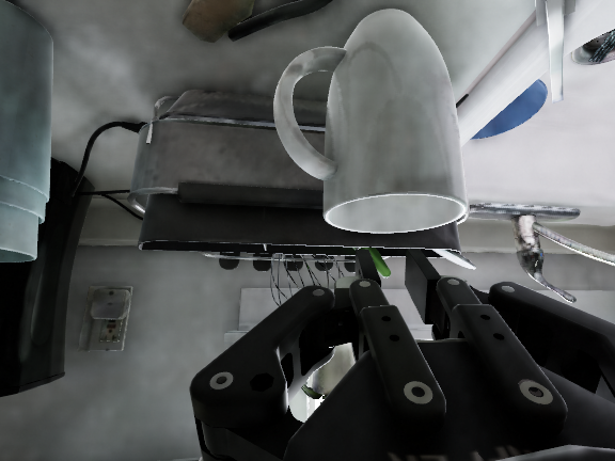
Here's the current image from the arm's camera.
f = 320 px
1. Is the point at (24, 181) nearer to the camera than the silver faucet at (524, 219), or the other way round?
the point at (24, 181)
2. Quick sanity check: the white mug at (378, 141) more than 10 centimetres out from the camera?
yes
3. Where along the depth axis is the point at (411, 336), counting from the camera? A rough figure will do. Write numbers in words.
eight centimetres
4. depth check: the point at (226, 113) beyond the point at (37, 347)?
no
5. Depth comparison between the point at (521, 22) and the point at (497, 362): which is farther?
the point at (521, 22)
